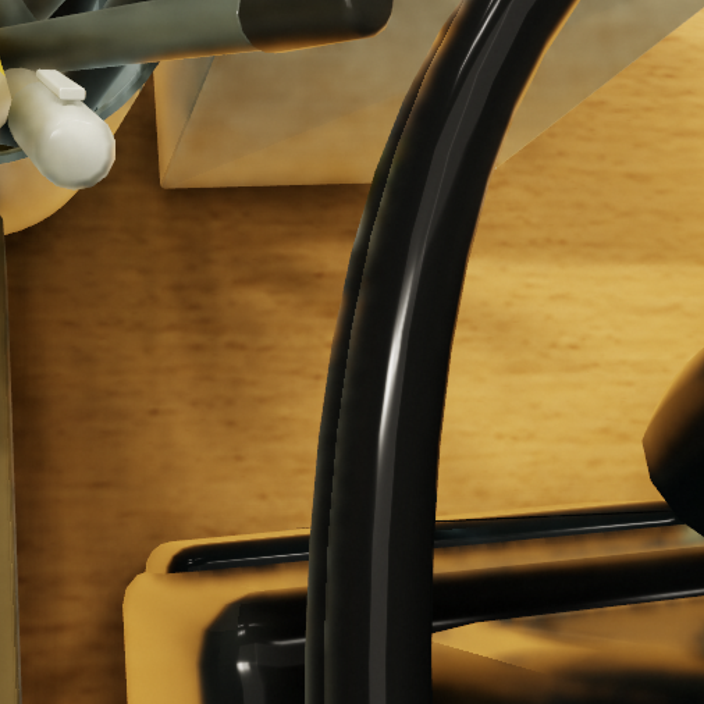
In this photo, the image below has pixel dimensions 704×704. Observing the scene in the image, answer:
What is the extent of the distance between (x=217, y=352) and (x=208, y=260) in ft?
0.064

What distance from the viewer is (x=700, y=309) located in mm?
287

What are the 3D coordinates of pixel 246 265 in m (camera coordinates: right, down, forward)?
(-0.022, -0.018, 0.262)

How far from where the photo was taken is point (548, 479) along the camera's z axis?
0.891ft

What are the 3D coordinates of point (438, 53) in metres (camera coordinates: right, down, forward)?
(0.006, -0.019, 0.078)

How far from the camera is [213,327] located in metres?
0.258

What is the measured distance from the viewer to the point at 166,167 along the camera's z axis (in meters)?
0.249

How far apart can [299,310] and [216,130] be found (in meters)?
0.052

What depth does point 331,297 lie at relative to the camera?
0.266 meters

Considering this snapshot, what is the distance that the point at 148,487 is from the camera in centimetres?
25.0

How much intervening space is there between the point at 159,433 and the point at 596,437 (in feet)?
0.310

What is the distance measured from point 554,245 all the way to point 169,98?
94mm

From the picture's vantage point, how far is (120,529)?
0.248 metres

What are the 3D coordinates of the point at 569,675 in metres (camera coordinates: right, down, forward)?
(0.014, 0.020, 0.082)

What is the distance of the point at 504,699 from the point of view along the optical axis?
0.285ft

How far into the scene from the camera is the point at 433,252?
7.4 cm
